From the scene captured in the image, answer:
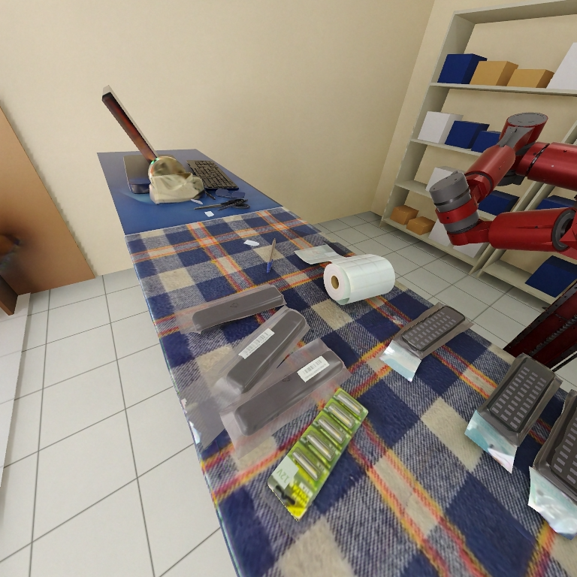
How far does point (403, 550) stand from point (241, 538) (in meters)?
0.159

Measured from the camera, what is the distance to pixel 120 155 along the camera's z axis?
124.1 cm

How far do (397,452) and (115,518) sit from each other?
1251 mm

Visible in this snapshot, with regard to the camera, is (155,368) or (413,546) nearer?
(413,546)

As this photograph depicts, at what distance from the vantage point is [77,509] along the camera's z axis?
0.948m

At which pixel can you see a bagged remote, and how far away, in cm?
(246,414), 29.7 cm

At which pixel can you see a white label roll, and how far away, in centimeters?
(342, 282), 45.6 centimeters

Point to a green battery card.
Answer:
(314, 448)

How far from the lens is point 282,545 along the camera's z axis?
0.229 m

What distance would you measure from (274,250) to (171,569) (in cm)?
118.7

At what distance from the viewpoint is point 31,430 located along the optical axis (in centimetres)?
113.7

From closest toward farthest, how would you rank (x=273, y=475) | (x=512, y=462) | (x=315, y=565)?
(x=315, y=565)
(x=273, y=475)
(x=512, y=462)

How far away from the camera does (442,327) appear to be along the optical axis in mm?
441

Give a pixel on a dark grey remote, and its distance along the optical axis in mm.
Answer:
(214, 315), 415 mm

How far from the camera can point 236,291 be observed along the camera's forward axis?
501mm

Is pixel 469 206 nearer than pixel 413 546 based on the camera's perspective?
No

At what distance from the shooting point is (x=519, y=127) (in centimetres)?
61.5

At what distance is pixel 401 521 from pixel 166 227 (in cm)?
77.4

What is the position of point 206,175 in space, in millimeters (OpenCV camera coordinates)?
(-355, -488, 1030)

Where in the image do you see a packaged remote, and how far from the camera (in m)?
(502, 409), 0.326 m

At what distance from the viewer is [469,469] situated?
0.952 feet

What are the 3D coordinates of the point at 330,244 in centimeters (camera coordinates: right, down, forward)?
(12.2, -12.7, 68.8)
